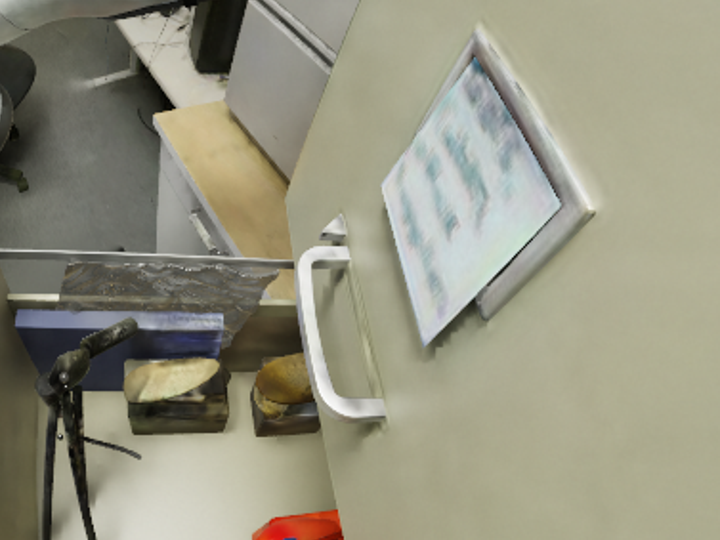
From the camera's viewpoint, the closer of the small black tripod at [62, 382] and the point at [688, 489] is the point at [688, 489].
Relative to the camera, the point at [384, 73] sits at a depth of 0.231 m.
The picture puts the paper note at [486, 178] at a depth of 0.149 m.
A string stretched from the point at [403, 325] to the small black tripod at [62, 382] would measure 0.288 m.
